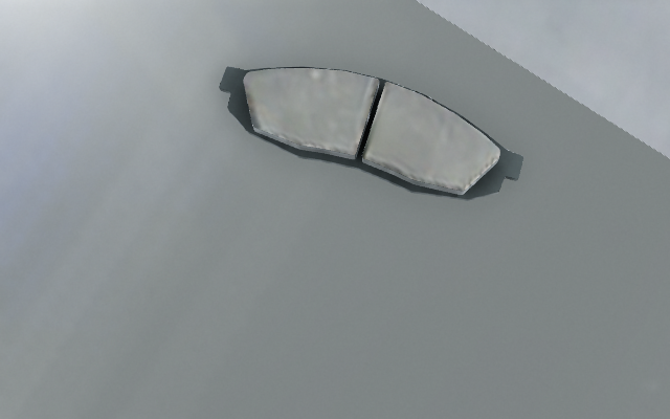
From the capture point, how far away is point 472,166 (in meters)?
0.556

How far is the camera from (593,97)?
4.552ft

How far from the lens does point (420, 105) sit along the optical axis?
1.836 ft

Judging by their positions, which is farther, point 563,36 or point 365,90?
point 563,36

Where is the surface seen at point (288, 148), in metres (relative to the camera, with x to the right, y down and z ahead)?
(-0.018, -0.024, 0.568)

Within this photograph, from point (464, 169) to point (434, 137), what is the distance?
0.016 metres

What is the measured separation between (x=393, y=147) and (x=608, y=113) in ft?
2.832

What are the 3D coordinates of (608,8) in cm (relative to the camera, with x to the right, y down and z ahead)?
(26.1, -19.1, 140.0)

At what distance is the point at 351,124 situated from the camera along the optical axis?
0.559 meters

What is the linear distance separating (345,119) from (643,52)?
35.01 inches

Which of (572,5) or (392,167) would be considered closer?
(392,167)

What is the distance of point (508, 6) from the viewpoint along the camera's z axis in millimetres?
1402

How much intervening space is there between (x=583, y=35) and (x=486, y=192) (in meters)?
0.867

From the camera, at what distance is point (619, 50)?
4.572 ft

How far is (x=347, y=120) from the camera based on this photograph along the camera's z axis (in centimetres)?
55.9

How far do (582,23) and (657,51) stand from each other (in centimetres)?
7.6

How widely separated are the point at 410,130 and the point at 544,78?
85.6 centimetres

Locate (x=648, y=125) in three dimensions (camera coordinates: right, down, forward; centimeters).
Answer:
(29.6, -7.9, 138.2)

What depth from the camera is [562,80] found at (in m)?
1.391

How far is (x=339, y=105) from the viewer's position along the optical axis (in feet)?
1.838

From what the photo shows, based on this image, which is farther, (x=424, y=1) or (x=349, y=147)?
(x=424, y=1)
